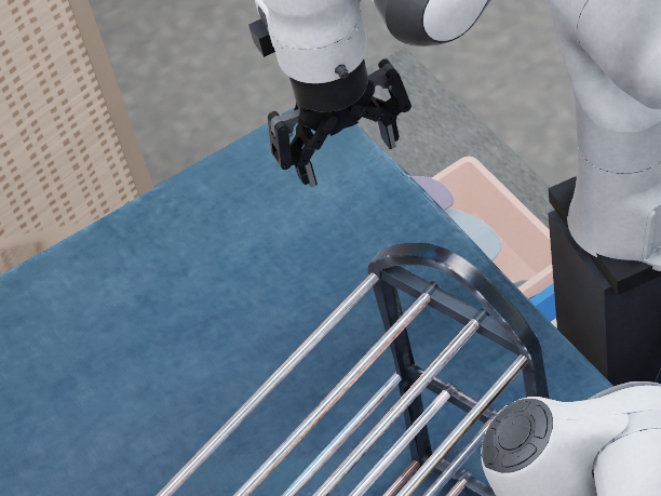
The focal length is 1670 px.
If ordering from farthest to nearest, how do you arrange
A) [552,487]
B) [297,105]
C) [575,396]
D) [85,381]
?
[85,381] > [575,396] > [297,105] > [552,487]

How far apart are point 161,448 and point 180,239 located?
314mm

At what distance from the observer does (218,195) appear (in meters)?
2.156

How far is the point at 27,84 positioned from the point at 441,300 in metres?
1.256

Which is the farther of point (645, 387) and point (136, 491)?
point (136, 491)

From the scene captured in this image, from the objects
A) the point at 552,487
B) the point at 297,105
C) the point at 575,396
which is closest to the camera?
the point at 552,487

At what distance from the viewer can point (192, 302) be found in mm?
2048

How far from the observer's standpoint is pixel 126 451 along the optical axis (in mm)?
1921

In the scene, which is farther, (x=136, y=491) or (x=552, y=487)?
(x=136, y=491)

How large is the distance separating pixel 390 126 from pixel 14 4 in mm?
997

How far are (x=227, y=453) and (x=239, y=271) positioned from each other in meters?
0.265

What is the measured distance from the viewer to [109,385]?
1.986m

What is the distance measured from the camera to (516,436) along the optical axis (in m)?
1.352

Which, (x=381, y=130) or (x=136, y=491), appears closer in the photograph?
(x=381, y=130)

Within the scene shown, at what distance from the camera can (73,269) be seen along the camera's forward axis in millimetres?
2112

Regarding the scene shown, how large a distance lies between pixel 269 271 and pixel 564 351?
1.261 ft

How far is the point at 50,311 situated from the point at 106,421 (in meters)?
0.193

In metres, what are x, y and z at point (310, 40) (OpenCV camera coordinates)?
(-0.018, -0.191, 1.541)

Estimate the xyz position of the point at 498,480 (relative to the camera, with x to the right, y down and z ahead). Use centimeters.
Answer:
(13.6, 18.9, 135.2)

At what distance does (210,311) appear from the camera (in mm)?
2034

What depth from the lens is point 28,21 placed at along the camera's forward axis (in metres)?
2.552

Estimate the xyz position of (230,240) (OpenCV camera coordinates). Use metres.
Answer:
(-0.125, -0.009, 2.103)

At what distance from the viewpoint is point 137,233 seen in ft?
7.001
